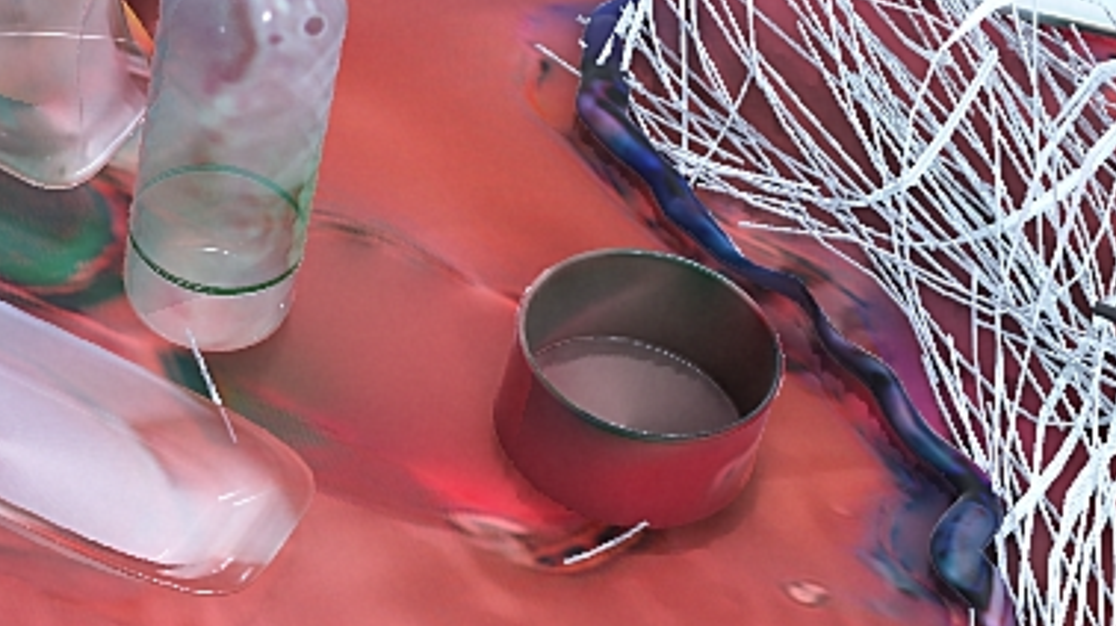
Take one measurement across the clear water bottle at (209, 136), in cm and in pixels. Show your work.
True span ≈ 6.6 cm
Endpoints: (142, 124), (321, 157)
Span in pixels = √((321 - 142)² + (157 - 124)²) = 182 px
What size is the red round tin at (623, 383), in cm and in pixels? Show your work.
True span ≈ 9.7 cm
Endpoints: (508, 354), (767, 421)
Span in pixels = √((767 - 508)² + (421 - 354)²) = 268 px
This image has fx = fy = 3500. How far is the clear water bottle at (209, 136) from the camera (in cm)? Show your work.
Distance = focal length · true span / span in pixels = 3500 · 6.6 / 182 = 126.9 cm
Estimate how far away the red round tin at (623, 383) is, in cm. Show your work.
Distance = focal length · true span / span in pixels = 3500 · 9.7 / 268 = 126.7 cm
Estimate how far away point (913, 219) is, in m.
1.391
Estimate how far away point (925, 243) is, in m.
1.405
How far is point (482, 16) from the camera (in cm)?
147.6
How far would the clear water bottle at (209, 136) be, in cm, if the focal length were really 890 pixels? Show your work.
Distance = focal length · true span / span in pixels = 890 · 6.6 / 182 = 32.3 cm
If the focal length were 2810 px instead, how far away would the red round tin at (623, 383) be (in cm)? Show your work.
Distance = focal length · true span / span in pixels = 2810 · 9.7 / 268 = 101.7 cm
